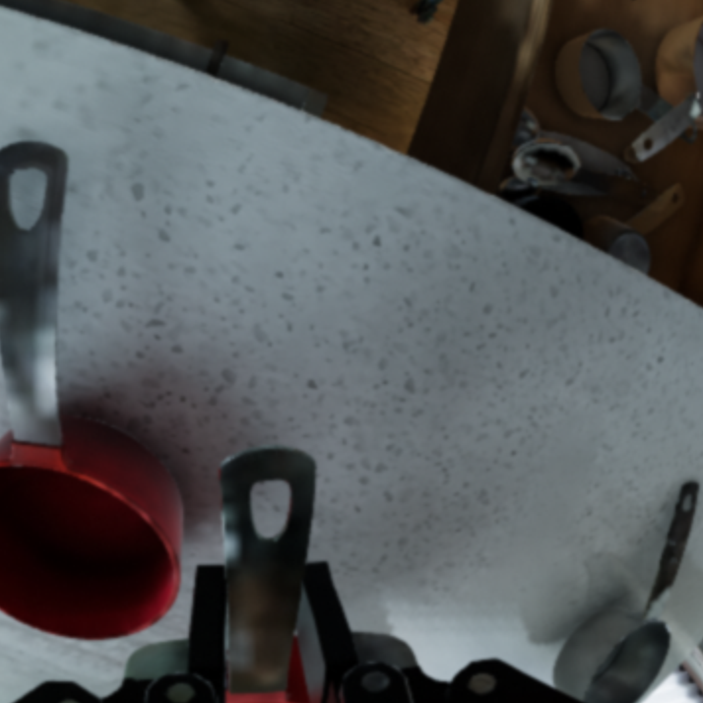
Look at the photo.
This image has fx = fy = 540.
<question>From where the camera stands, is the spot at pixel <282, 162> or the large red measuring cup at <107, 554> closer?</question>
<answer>the spot at pixel <282, 162></answer>
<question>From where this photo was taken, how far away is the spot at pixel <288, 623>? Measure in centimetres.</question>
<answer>12.0 centimetres</answer>
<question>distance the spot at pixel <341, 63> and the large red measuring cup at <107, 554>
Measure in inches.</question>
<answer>39.5 inches</answer>
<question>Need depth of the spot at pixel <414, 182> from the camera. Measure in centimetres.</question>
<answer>14.9 centimetres</answer>
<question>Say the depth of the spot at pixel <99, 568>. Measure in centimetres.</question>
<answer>17.1 centimetres</answer>
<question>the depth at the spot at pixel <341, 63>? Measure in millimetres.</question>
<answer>944 millimetres</answer>
